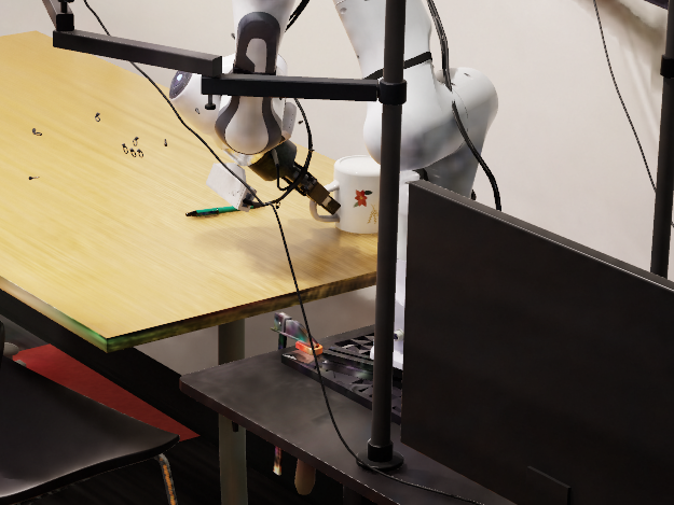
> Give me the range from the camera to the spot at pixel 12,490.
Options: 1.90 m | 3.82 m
3.82 m
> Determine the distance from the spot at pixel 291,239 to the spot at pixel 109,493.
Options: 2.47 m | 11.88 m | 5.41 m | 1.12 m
1.12 m
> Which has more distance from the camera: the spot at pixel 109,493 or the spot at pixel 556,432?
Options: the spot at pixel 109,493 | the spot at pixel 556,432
the spot at pixel 109,493
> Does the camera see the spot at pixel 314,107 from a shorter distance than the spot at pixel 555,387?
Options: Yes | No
No
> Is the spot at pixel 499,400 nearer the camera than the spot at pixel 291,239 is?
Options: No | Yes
Yes
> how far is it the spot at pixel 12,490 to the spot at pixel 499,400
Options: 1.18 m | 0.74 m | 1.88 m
1.18 m
